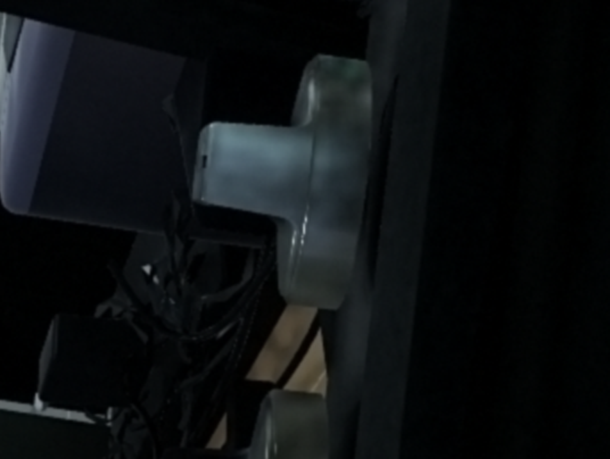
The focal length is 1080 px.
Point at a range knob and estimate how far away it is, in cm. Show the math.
Pixel: (336, 143)
Edge pixels: (194, 165), (365, 187)
Apparent span = sqrt((365 - 194)^2 + (187 - 165)^2) = 172 px
True span: about 3.3 cm
Depth = focal length * true span / apparent span = 1080 * 3.3 / 172 = 20.7 cm
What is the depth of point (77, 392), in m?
0.856
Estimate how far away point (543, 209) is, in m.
0.152
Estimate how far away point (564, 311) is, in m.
0.144
